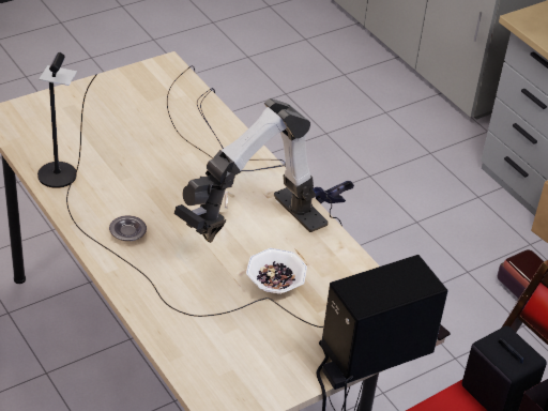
the spot at (318,122) distance from lens - 5.3 m
which farther the computer at pixel (400,310) vs the spot at (429,391) - the spot at (429,391)
the spot at (130,407) observed depth - 4.1 m
more remote of the spot at (74,272) and the white bowl at pixel (291,257) - the spot at (74,272)
estimated depth of the black plate at pixel (132,224) - 3.7 m
the spot at (257,383) depth estimate - 3.2 m
range to the spot at (400,234) - 4.8 m
range to the spot at (424,396) - 4.2 m
